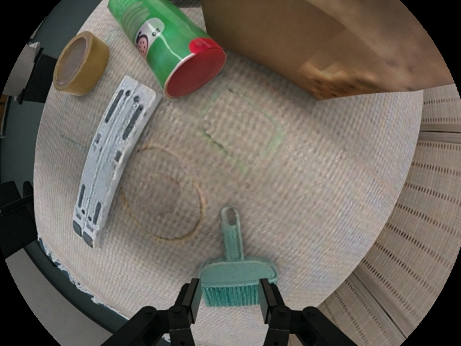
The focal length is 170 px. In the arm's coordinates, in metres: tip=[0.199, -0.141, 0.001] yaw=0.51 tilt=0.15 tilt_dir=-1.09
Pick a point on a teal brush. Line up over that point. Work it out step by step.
Teal brush: at (228, 272)
Where the gripper would land: (230, 240)
Error right in the picture: about -0.002 m
Error up in the picture: about -0.054 m
Picture right, in the arm's axes = (cos(yaw), sin(yaw)) = (cos(0.51), sin(0.51)) = (0.873, 0.488)
Picture up, in the arm's axes = (-sin(yaw), cos(yaw)) = (-0.488, 0.873)
Move = error right * picture right + error up * picture up = -0.002 * (0.873, 0.488) + (-0.054) * (-0.488, 0.873) = (0.025, -0.048) m
Target = tip + move = (0.199, -0.141) + (0.025, -0.048) = (0.224, -0.189) m
Length of the move = sqrt(0.025^2 + (-0.048)^2) = 0.054 m
Lined up before the move (within 0.02 m)? 0.054 >= 0.02, so no
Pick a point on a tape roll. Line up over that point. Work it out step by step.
Tape roll: at (86, 75)
Where the gripper would land: (230, 240)
Error right in the picture: about -0.197 m
Error up in the picture: about 0.227 m
Picture right, in the arm's axes = (cos(yaw), sin(yaw)) = (cos(0.51), sin(0.51)) = (0.873, 0.488)
Picture up, in the arm's axes = (-sin(yaw), cos(yaw)) = (-0.488, 0.873)
Move = error right * picture right + error up * picture up = -0.197 * (0.873, 0.488) + 0.227 * (-0.488, 0.873) = (-0.283, 0.102) m
Target = tip + move = (0.199, -0.141) + (-0.283, 0.102) = (-0.084, -0.039) m
Length of the move = sqrt((-0.283)^2 + 0.102^2) = 0.301 m
Lined up before the move (within 0.02 m)? 0.301 >= 0.02, so no
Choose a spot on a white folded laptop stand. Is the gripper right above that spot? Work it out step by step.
White folded laptop stand: at (136, 97)
Where the gripper would land: (230, 240)
Error right in the picture: about -0.109 m
Error up in the picture: about 0.178 m
Picture right, in the arm's axes = (cos(yaw), sin(yaw)) = (cos(0.51), sin(0.51)) = (0.873, 0.488)
Picture up, in the arm's axes = (-sin(yaw), cos(yaw)) = (-0.488, 0.873)
Move = error right * picture right + error up * picture up = -0.109 * (0.873, 0.488) + 0.178 * (-0.488, 0.873) = (-0.182, 0.102) m
Target = tip + move = (0.199, -0.141) + (-0.182, 0.102) = (0.017, -0.039) m
Length of the move = sqrt((-0.182)^2 + 0.102^2) = 0.209 m
Lined up (within 0.02 m)? 0.209 >= 0.02, so no
